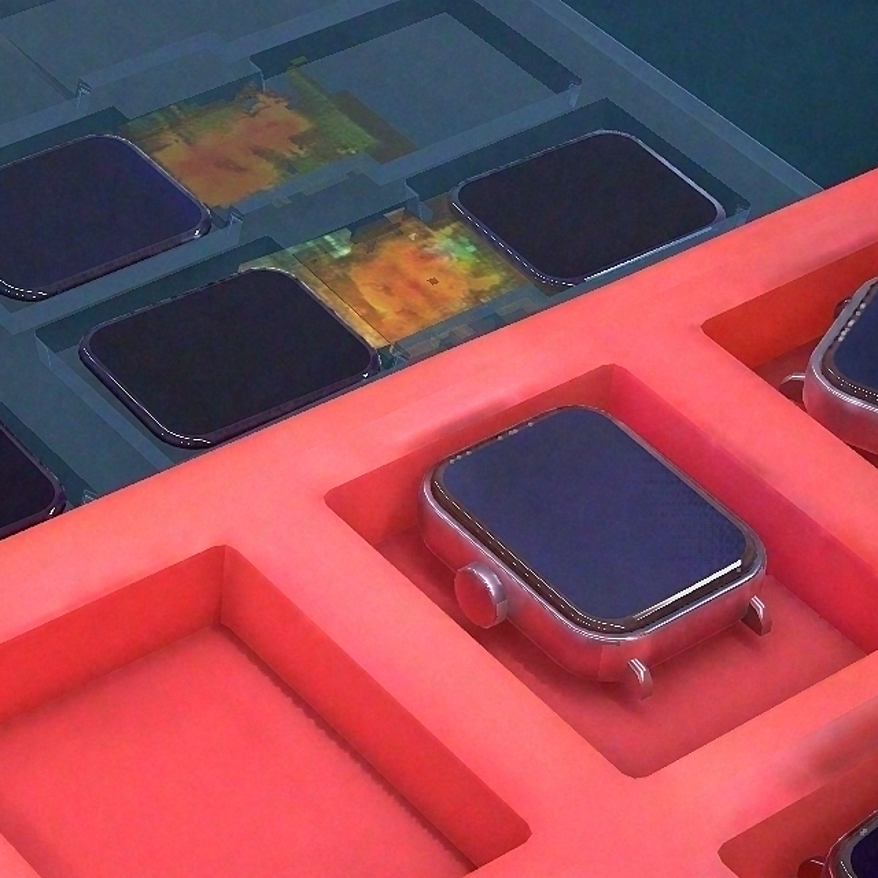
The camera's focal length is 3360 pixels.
the finished watch at pixel [597, 605] span across = 4 cm
